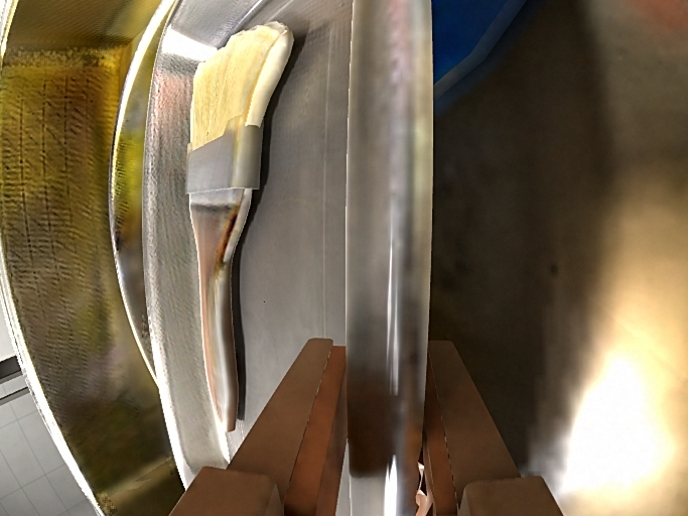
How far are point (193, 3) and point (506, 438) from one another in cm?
22.4

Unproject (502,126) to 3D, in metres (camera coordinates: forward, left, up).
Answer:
(0.088, -0.041, 0.035)

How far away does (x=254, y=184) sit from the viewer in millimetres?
127

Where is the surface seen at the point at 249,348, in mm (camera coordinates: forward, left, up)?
(154, 41, -38)

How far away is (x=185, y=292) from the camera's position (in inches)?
7.73

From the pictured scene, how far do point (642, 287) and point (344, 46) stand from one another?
97 mm

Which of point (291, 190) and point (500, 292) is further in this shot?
point (291, 190)

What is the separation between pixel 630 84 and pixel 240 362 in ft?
0.58

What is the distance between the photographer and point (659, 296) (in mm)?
62

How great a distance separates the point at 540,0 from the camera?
7.0cm

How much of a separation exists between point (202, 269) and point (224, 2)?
124 millimetres

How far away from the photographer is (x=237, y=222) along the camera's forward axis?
134 mm

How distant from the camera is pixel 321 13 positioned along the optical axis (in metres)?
0.10

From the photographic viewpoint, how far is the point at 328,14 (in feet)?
0.32

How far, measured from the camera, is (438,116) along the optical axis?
0.10m

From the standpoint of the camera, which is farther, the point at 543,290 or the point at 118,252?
the point at 118,252

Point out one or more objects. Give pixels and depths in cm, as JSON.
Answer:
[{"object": "bristle brush", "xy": [227, 96], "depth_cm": 12.8}]

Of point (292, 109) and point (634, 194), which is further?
point (292, 109)
